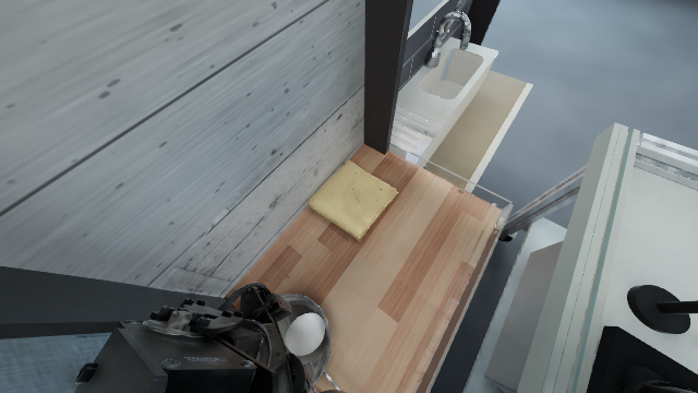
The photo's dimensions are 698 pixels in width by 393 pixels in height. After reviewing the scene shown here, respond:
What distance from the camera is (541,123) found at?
1.081 meters

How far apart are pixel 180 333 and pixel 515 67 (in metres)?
1.774

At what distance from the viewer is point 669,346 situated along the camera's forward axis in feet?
0.938

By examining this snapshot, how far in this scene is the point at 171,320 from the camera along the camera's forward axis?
79 millimetres

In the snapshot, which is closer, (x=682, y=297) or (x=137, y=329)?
(x=137, y=329)

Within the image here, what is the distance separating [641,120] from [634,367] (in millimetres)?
1472

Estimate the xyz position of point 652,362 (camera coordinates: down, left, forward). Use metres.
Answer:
(0.176, -0.321, 0.235)

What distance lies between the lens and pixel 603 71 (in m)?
1.230

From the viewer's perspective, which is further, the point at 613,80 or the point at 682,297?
the point at 613,80

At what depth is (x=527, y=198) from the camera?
904mm

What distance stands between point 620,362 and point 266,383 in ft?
1.239

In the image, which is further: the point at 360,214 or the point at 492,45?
the point at 492,45

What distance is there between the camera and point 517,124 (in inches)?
42.75

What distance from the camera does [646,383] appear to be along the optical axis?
8.37 inches

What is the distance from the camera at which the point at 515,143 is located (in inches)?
40.72

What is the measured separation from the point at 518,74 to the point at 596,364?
4.913 feet

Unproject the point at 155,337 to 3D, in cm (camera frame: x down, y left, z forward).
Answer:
(4.4, 6.1, 7.0)
